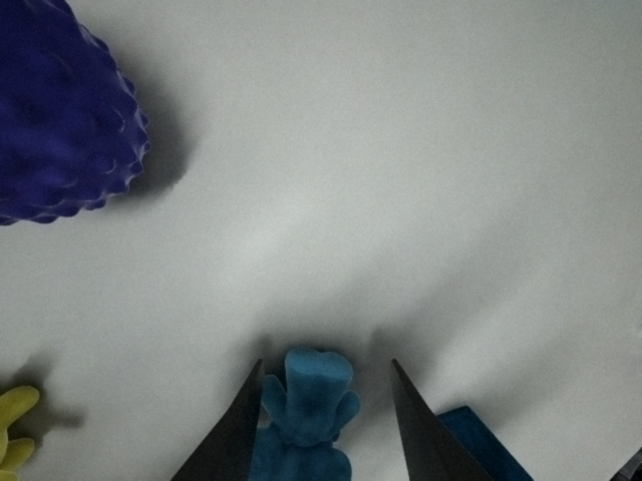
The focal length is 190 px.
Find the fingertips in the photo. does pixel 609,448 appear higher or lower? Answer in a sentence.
In the photo, pixel 609,448 appears lower than the fingertips.
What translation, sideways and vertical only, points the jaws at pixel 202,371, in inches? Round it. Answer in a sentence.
The offset is 3 inches left and 1 inch down.
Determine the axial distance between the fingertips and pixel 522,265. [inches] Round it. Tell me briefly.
Close to 2 inches.
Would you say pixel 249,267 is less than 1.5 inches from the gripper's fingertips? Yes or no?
No
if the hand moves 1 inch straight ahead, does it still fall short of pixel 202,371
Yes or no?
No
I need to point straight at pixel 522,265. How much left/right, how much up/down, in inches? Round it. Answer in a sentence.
Adjust 6 inches right and 2 inches up.
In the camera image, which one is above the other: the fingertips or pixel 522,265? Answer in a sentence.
In the camera image, pixel 522,265 is above the fingertips.
